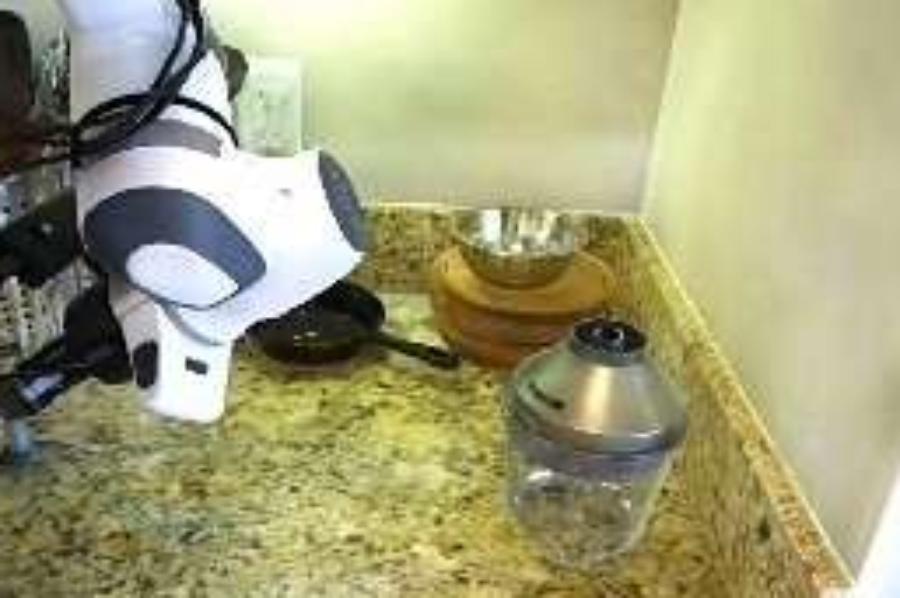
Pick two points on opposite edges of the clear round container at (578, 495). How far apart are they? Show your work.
Actual size ≈ 10.9 cm
Opposite edges: (505, 481), (650, 510)
Size in the image = sqrt((650 - 505)^2 + (510 - 481)^2) = 148 px
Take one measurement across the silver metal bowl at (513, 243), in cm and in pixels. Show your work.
Actual size ≈ 11.0 cm
Opposite edges: (462, 250), (577, 250)
Size in the image = 577 - 462 = 115 px
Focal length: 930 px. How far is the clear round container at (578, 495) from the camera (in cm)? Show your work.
Distance = focal length * actual size / size in the image = 930 * 10.9 / 148 = 68.5 cm
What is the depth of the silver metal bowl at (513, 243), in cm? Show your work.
Distance = focal length * actual size / size in the image = 930 * 11.0 / 115 = 89.0 cm
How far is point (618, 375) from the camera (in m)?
0.635
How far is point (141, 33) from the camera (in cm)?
53.6
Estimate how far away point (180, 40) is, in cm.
52.9
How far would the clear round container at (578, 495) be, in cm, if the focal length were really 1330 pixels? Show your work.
Distance = focal length * actual size / size in the image = 1330 * 10.9 / 148 = 98.0 cm
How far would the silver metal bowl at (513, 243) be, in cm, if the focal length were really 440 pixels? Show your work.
Distance = focal length * actual size / size in the image = 440 * 11.0 / 115 = 42.1 cm
